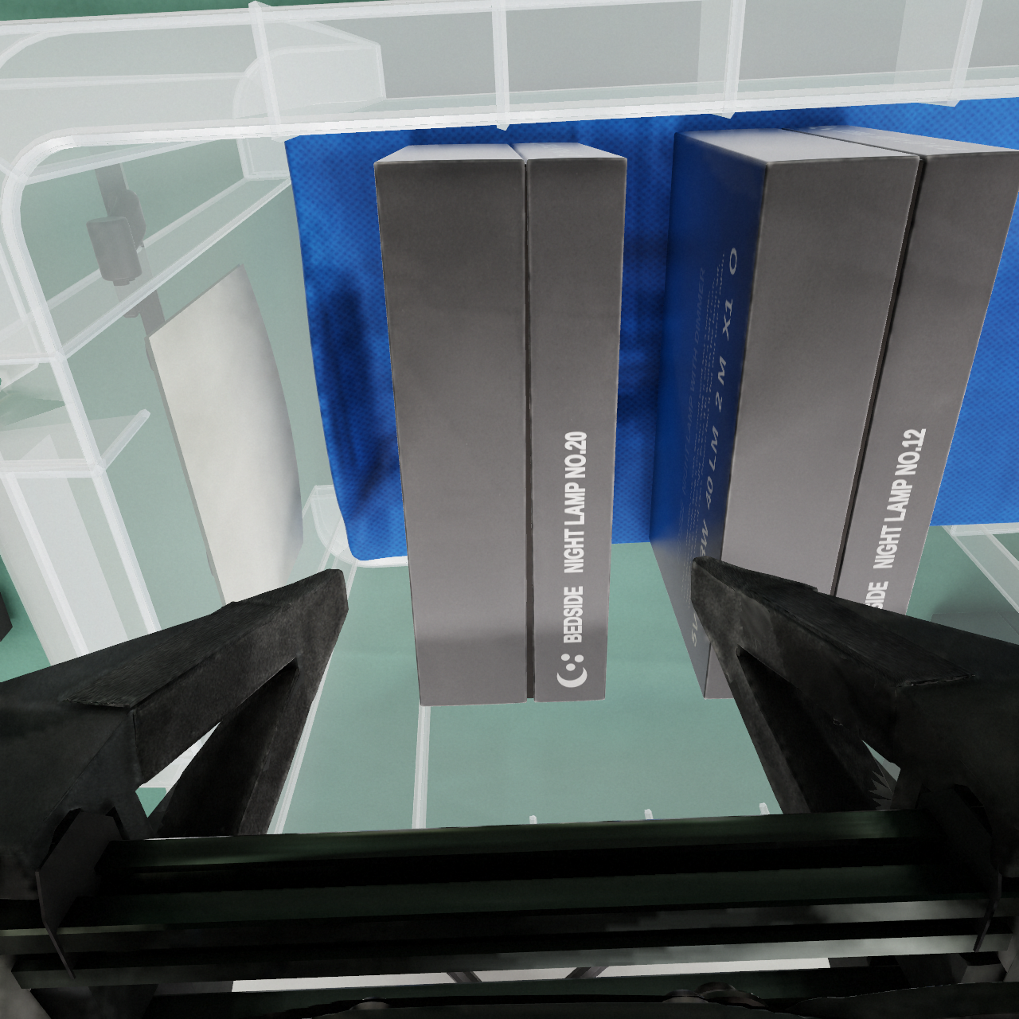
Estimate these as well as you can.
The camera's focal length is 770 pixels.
Q1. How long is the dark grey box located at x=479, y=195 at its longest point?
A1. ~14.1 cm

Q2. open gripper how much for the dark grey box located at x=479, y=195?
A2. ~3.1 cm

Q3. Please report the distance between the lens and the dark grey box located at x=479, y=195.
A3. ~15.7 cm

